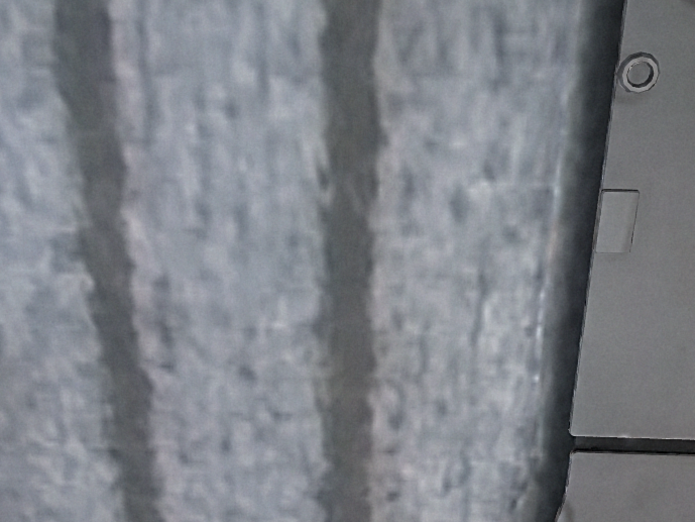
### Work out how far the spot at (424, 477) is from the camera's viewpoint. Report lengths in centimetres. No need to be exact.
14cm

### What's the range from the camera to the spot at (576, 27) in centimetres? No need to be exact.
11cm

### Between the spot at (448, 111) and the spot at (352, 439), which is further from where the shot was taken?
the spot at (352, 439)

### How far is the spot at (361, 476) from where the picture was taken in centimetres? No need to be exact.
14cm

